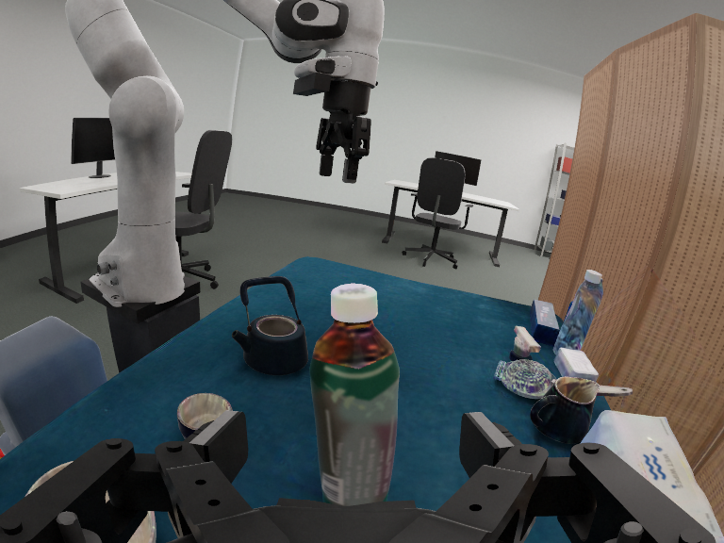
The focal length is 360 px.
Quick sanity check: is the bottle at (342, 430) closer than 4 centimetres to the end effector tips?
No.

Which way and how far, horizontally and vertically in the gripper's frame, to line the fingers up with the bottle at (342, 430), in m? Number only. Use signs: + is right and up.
[-0.009, -0.037]

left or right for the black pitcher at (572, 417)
right

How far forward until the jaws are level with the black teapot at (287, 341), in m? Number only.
0.333

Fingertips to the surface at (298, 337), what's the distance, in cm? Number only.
35.6

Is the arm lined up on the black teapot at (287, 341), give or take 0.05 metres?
No.

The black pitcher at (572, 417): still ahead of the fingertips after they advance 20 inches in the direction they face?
No.

